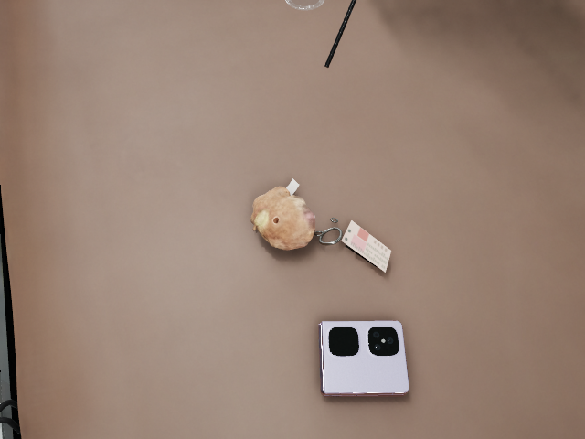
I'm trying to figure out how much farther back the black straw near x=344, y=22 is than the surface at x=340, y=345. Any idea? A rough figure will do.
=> Something like 14 centimeters.
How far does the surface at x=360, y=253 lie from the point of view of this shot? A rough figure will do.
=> Looks like 62 centimeters.
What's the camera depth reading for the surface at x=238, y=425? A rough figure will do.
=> The surface at x=238, y=425 sits about 54 centimeters away.
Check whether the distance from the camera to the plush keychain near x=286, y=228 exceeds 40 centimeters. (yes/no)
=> Yes
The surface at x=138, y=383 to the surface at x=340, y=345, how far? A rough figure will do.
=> Roughly 21 centimeters.
